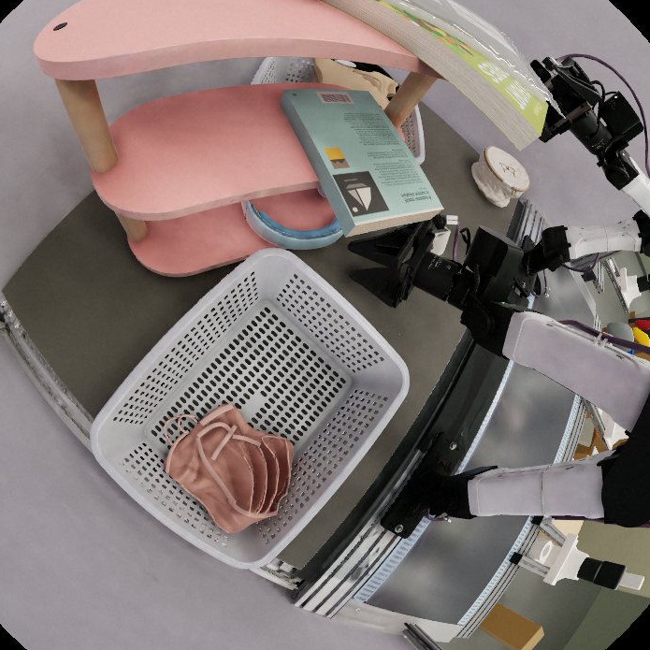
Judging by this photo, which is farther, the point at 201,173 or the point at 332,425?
the point at 332,425

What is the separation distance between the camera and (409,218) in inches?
11.95

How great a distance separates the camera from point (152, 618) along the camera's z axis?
6.24 inches

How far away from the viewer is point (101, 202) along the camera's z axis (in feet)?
1.261

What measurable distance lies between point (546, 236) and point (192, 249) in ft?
2.448

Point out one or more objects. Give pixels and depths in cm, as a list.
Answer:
- pale teal book [358, 147]: 29.1 cm
- grey basket [392, 374]: 39.8 cm
- green book [471, 72]: 13.5 cm
- pink tiered shelf [192, 225]: 40.7 cm
- cream bag [495, 166]: 61.9 cm
- pink garment [227, 462]: 36.3 cm

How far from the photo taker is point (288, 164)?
11.31 inches

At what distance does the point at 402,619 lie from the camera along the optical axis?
0.409 metres

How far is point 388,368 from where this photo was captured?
0.399 meters

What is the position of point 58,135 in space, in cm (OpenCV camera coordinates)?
(-36.5, -26.3, 23.6)

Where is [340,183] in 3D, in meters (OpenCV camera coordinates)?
(0.016, -0.138, 0.272)

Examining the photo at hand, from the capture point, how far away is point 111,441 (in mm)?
276

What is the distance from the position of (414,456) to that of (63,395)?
1.954ft

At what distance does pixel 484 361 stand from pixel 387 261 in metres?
0.361

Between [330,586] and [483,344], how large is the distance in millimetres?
475

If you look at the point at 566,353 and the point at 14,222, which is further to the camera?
the point at 14,222

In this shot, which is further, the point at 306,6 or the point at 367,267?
the point at 367,267

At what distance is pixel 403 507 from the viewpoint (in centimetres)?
43.5
